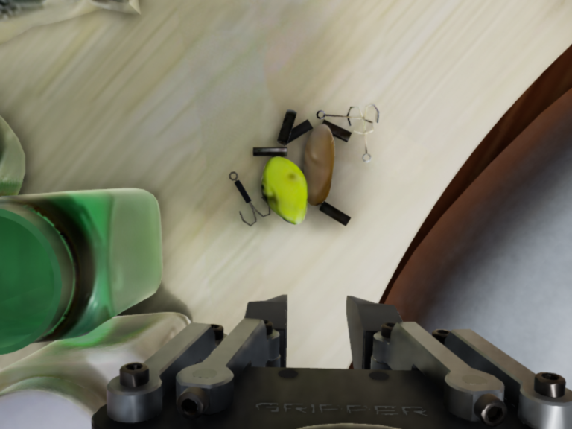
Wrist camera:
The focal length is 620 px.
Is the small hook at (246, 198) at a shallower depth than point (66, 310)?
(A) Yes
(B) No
B
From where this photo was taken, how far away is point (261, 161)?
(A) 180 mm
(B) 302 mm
B
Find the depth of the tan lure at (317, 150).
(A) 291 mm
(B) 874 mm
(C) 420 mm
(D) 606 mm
A
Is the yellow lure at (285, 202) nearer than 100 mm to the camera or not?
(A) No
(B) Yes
A
